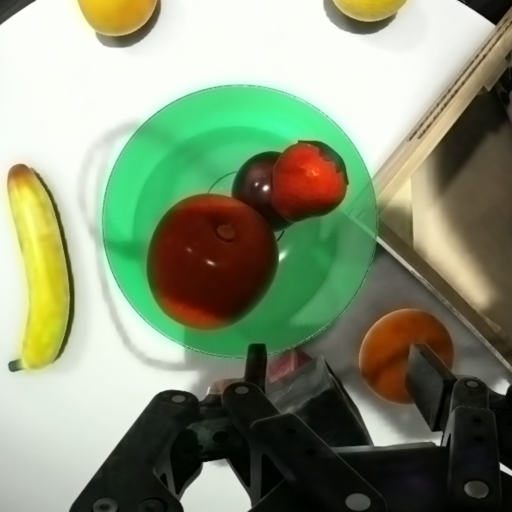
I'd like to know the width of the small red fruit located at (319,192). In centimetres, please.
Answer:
4.2 cm
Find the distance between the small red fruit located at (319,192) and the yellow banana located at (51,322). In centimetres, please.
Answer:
22.3 cm
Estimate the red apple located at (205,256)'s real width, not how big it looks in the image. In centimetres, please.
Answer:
6.9 cm
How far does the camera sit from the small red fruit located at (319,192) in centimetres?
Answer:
19.8 cm
